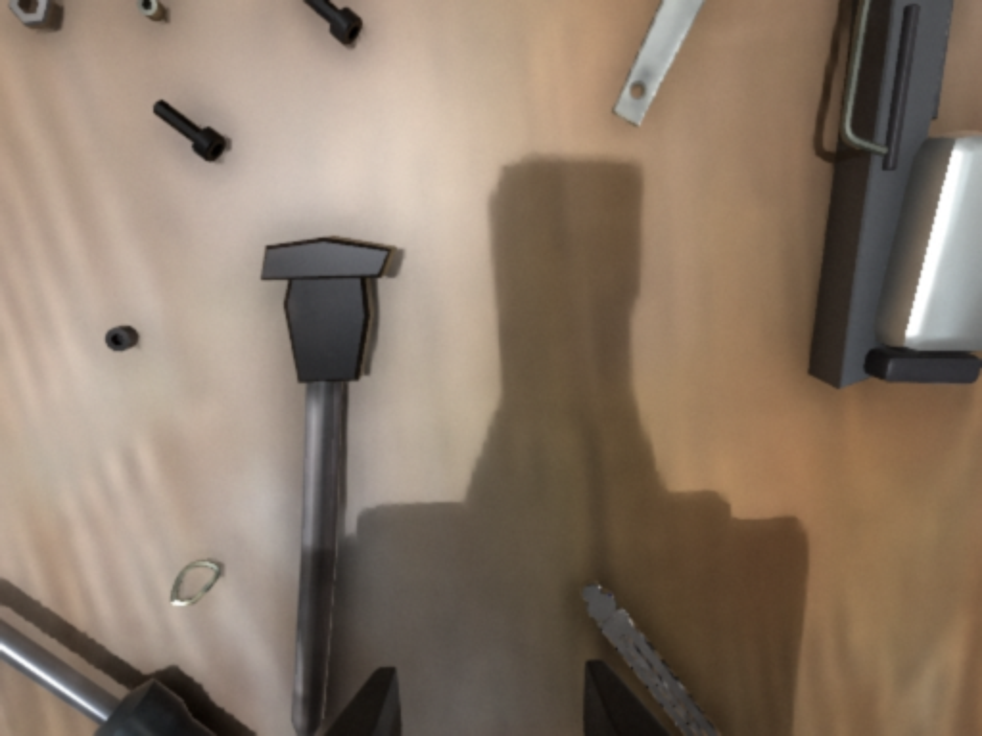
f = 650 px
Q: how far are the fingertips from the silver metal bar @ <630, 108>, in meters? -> approx 0.10m
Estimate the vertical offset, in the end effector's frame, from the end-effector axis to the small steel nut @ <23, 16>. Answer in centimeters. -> You'd move 10cm up.
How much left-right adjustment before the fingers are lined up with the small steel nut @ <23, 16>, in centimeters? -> I'd say 8cm left.
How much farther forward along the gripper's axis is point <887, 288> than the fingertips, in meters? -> About 0.03m.
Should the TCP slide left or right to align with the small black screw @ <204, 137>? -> That's left.
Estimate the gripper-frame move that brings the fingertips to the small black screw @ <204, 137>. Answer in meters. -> Shift 0.05m left, 0.08m up and 0.04m forward.
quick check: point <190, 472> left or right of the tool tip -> Looks like left.
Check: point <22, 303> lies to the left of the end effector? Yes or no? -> yes
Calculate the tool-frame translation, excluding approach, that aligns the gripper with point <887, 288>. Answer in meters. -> Shift 0.07m right and 0.06m up.
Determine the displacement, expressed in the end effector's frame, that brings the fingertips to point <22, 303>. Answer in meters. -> It's 0.09m left, 0.05m up and 0.04m forward.
